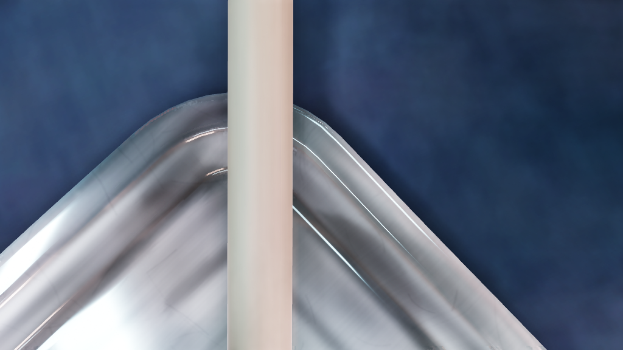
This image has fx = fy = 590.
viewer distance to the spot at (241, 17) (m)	0.145
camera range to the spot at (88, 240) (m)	0.161
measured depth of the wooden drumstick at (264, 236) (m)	0.144
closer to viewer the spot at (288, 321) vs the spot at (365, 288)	spot at (288, 321)
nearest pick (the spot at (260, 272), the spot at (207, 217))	spot at (260, 272)
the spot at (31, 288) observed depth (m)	0.159
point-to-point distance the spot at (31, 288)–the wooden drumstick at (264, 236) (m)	0.067
